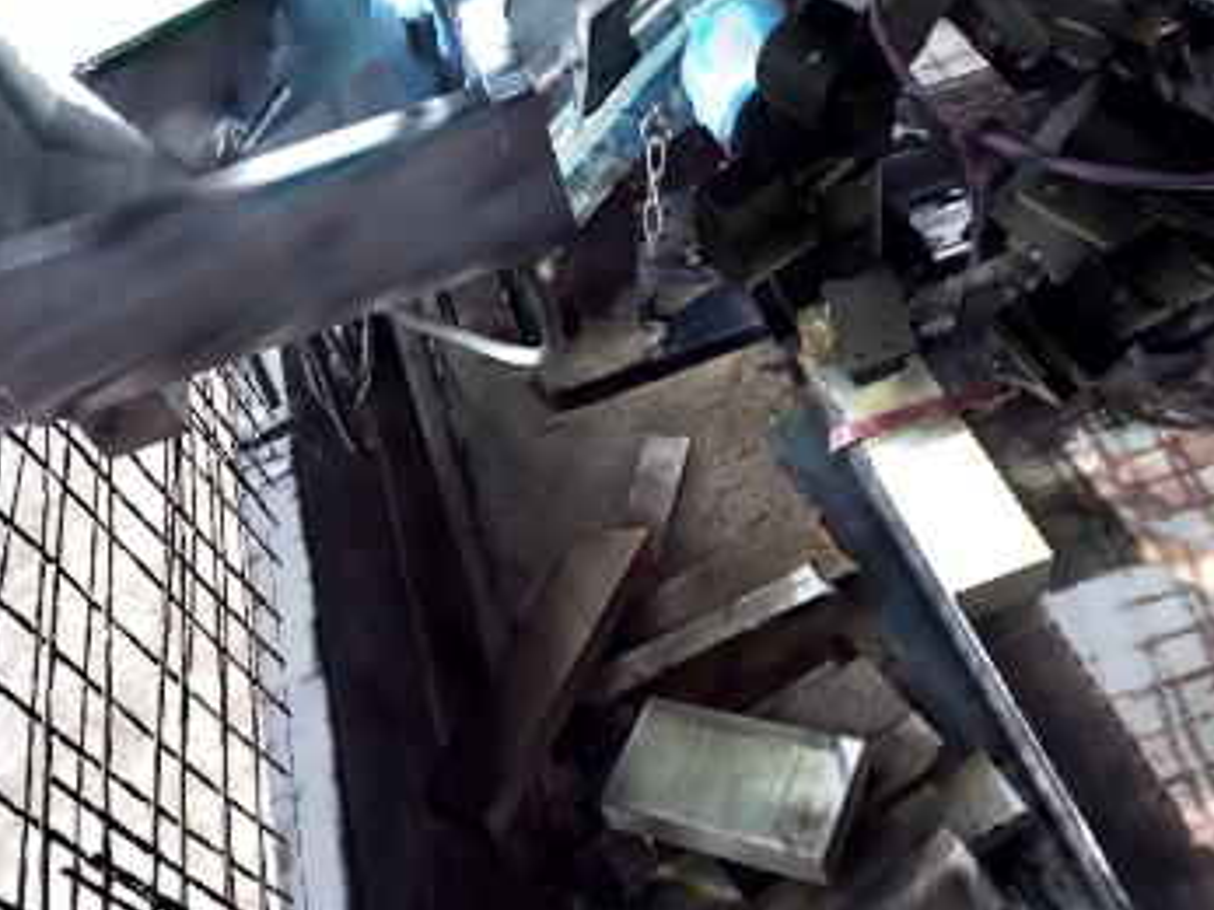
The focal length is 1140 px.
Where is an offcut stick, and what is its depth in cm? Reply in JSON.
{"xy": [690, 649], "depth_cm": 69.1}
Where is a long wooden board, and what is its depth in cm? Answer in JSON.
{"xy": [586, 589], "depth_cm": 72.3}
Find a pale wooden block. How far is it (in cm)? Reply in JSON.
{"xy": [963, 523], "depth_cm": 75.0}
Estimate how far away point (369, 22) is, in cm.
34.8
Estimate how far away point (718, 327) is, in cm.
96.6
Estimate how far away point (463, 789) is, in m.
0.609
